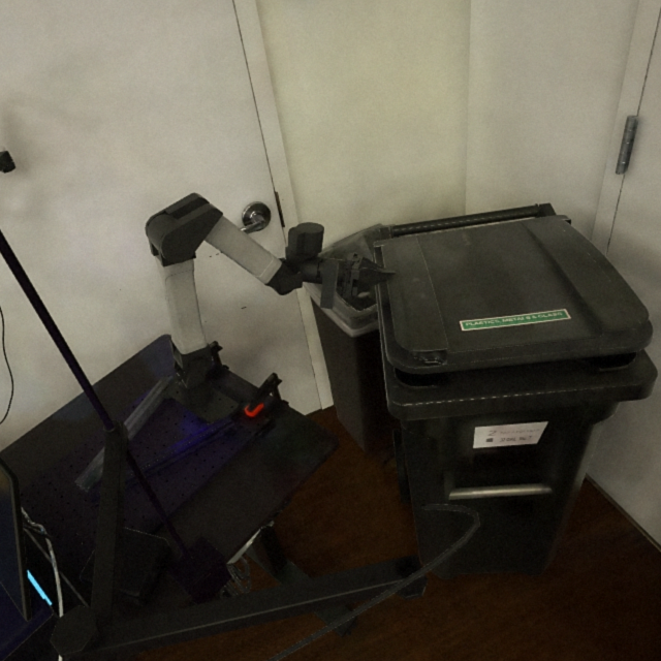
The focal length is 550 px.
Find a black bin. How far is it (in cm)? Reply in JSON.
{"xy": [497, 347], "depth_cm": 93.2}
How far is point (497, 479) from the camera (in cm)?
130.6
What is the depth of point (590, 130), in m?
1.273
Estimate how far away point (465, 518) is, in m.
1.409
